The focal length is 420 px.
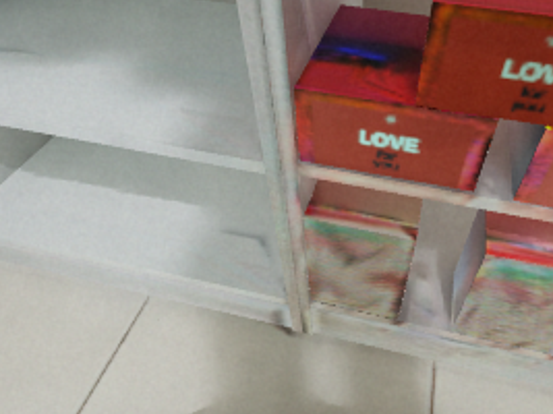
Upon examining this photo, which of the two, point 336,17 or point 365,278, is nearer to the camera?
point 336,17

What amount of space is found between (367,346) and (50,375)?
16.31 inches

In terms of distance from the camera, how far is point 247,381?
1.956 feet

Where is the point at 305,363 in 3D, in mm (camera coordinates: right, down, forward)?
(51, 204, 598)

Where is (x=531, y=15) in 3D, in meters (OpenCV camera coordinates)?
(0.141, -0.106, 0.195)

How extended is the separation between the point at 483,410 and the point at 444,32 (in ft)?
1.639

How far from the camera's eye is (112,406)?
1.989 feet

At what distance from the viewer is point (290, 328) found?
24.83 inches

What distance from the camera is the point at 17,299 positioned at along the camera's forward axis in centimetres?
72.4

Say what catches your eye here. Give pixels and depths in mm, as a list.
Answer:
- red gift box (359,56): 313 mm

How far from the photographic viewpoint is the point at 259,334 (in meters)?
0.632

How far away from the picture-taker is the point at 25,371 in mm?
653

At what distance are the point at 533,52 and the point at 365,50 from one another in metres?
0.138

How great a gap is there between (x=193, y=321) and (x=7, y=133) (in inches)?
16.21

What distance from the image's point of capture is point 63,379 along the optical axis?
63.8 cm

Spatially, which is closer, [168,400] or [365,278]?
[365,278]

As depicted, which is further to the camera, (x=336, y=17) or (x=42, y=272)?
(x=42, y=272)

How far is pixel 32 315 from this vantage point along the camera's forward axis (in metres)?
0.703
